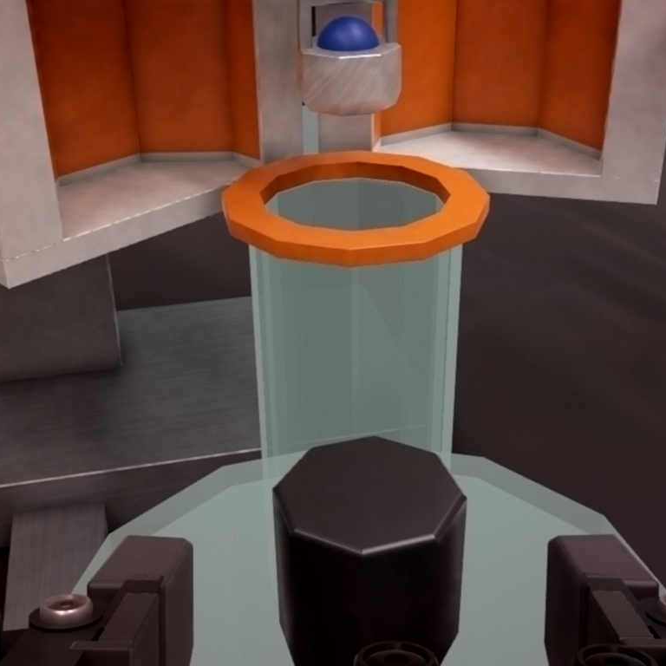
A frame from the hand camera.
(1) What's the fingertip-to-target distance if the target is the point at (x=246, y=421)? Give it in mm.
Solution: 162 mm
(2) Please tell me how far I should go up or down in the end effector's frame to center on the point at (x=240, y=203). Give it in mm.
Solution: Up 51 mm
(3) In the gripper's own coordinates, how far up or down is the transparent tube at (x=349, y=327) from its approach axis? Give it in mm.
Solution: Up 26 mm
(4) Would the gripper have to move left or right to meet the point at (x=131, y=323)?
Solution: Left
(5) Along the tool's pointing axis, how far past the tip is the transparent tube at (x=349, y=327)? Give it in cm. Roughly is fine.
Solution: 7 cm
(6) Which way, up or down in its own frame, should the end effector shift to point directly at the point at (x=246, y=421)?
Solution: Down
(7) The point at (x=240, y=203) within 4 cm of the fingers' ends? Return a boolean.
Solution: False
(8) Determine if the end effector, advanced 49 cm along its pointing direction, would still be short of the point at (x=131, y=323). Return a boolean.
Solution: False
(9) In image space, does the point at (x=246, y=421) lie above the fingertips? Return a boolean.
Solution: True
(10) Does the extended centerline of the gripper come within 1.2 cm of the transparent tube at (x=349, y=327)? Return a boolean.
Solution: False
